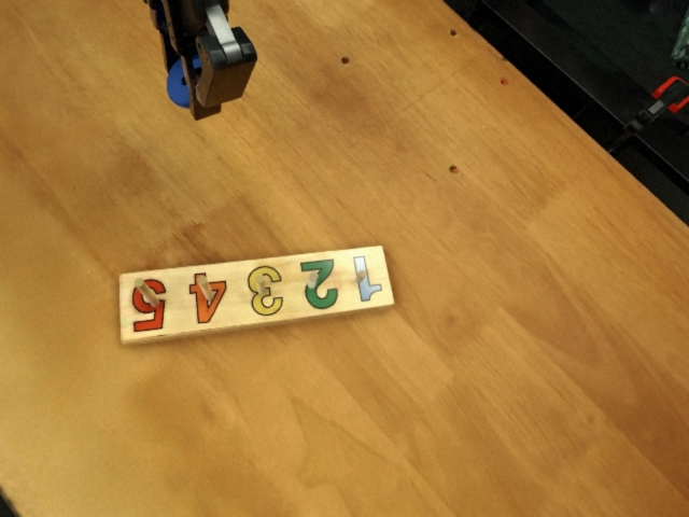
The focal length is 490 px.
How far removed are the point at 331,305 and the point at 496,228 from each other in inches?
7.09

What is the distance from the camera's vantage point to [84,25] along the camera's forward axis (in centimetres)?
47.2

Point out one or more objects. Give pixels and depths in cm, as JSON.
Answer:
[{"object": "wooden peg board", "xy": [229, 301], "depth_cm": 38.9}]

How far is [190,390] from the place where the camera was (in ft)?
1.223

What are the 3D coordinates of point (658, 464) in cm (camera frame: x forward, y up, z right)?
(40.7, -17.2, 26.2)

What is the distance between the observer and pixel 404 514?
365 mm

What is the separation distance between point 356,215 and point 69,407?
0.273m

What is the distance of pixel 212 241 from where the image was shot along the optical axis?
0.416 metres

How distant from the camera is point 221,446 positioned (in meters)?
0.363

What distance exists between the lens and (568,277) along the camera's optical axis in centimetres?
45.6

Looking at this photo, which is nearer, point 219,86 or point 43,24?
point 219,86

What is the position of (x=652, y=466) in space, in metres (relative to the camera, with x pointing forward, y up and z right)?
(0.406, -0.173, 0.256)

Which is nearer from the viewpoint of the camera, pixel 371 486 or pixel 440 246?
pixel 371 486

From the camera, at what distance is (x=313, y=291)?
0.402 m

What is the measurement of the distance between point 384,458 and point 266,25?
0.430 m

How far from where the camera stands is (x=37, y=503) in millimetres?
333

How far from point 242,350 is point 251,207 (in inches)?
4.97

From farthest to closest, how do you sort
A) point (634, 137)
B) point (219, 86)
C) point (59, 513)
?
point (634, 137)
point (59, 513)
point (219, 86)
